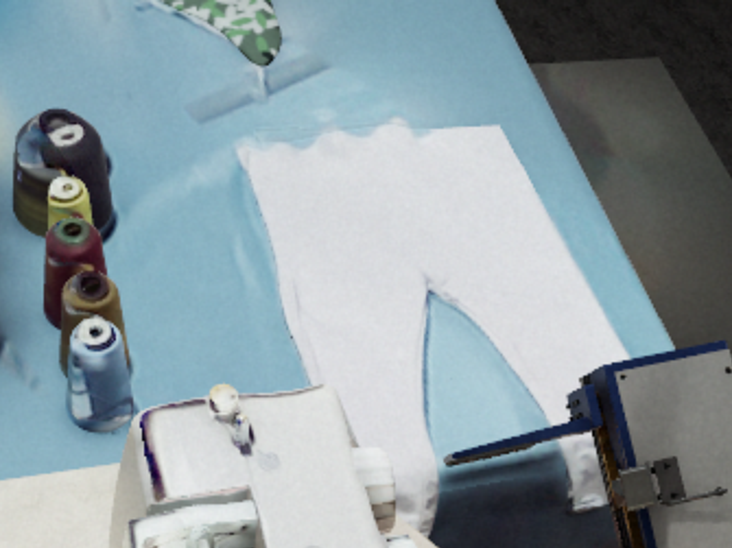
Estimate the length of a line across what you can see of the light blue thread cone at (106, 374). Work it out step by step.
Physical size ≈ 4.9 cm
Edge pixels: (68, 374), (128, 374)
Size in the image = 128 - 68 = 60 px
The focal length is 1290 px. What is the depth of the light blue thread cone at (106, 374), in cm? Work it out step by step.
Depth = focal length * physical size / size in the image = 1290 * 4.9 / 60 = 105.4 cm
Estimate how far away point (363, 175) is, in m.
1.380
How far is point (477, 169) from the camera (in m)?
1.425
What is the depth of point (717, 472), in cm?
78.2
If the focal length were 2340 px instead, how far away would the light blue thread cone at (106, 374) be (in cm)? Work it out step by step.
Depth = focal length * physical size / size in the image = 2340 * 4.9 / 60 = 191.1 cm
